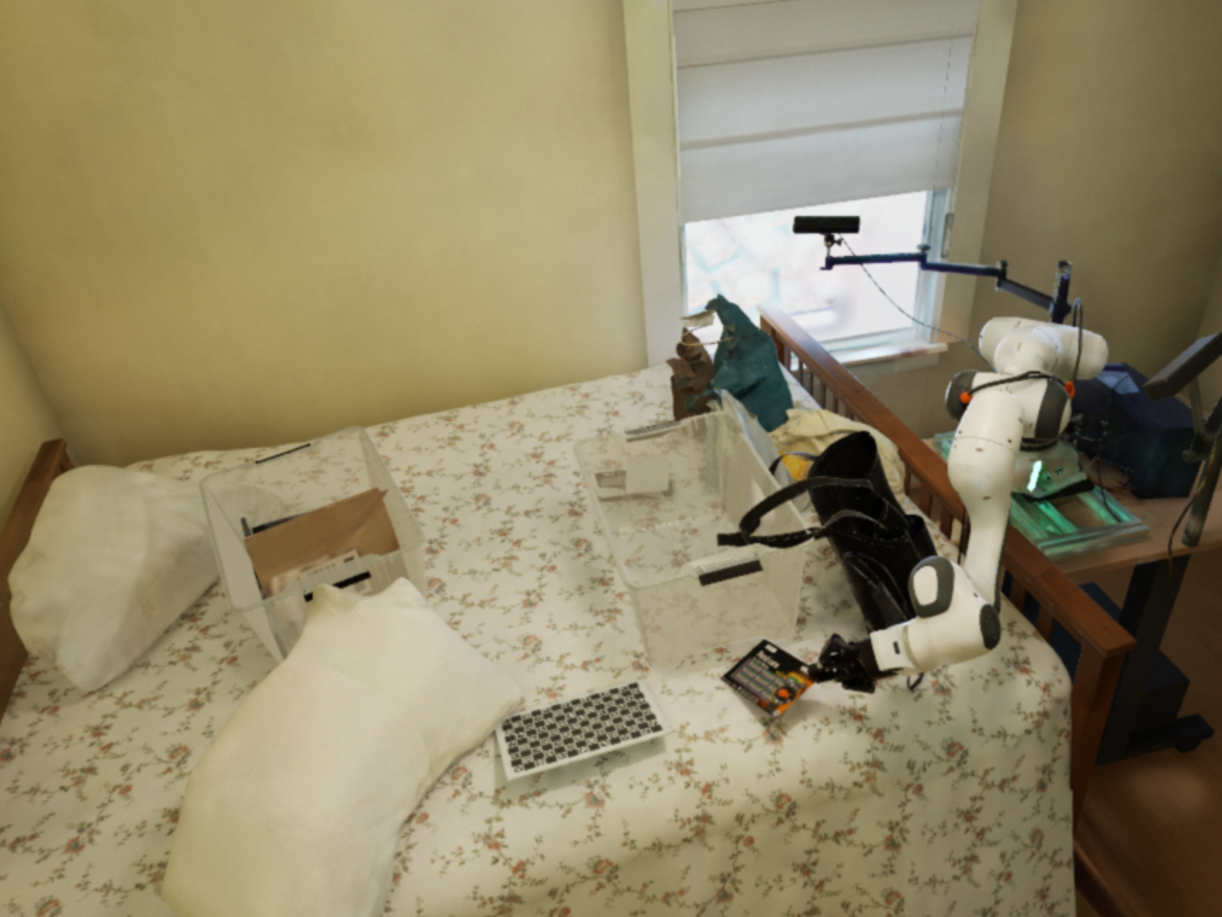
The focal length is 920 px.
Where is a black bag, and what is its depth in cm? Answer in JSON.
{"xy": [840, 503], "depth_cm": 199.0}
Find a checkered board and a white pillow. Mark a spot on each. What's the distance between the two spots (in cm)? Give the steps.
Checkered board: at (625, 722), depth: about 170.7 cm
White pillow: at (247, 849), depth: about 138.7 cm
Difference across the image: about 57.3 cm
Depth difference = 170.7 - 138.7 = 32.0 cm
Straight-line distance = sqrt(difference across the image^2 + depth difference^2) = sqrt(57.3^2 + 32.0^2) = 65.6 cm
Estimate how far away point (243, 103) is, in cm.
238.1
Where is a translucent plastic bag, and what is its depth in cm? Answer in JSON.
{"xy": [733, 415], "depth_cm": 210.7}
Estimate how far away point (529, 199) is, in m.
2.678
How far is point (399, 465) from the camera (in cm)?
260.8
